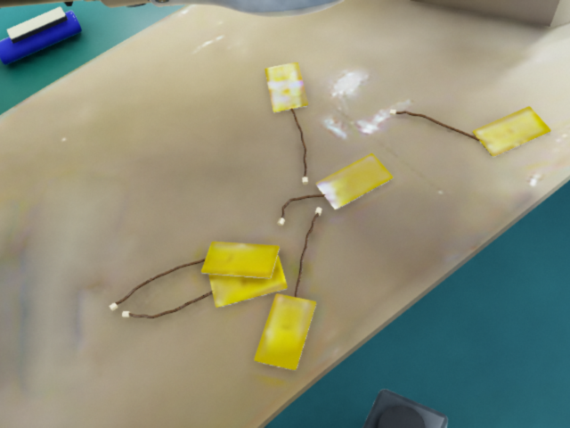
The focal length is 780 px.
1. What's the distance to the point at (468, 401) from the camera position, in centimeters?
Around 107.6 centimetres
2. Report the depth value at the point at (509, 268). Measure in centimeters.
Around 118.6 centimetres
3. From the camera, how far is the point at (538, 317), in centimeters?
Around 113.5 centimetres
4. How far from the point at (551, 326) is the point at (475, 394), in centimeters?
Around 15.5 centimetres
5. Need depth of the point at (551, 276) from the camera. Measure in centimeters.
Around 117.0 centimetres
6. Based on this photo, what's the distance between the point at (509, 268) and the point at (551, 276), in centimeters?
Around 6.1 centimetres
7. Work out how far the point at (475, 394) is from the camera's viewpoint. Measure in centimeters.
Around 108.1 centimetres
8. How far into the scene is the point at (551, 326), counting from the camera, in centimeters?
Around 112.4 centimetres
